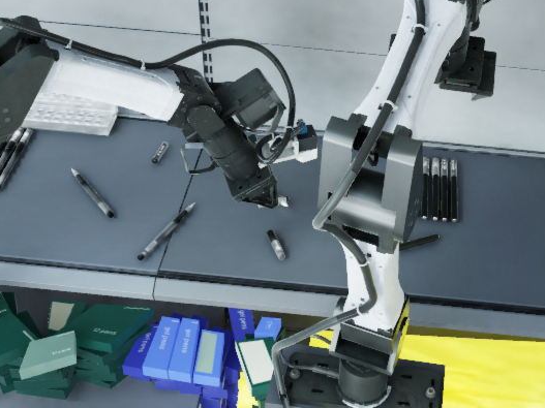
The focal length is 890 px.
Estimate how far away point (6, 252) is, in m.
1.313
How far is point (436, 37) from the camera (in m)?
0.889
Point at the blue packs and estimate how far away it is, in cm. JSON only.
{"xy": [163, 337], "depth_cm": 165.4}
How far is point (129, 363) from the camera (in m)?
1.634
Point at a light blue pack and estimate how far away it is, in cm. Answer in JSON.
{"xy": [182, 354], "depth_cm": 162.4}
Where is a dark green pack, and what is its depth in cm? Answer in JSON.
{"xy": [103, 337], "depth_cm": 162.3}
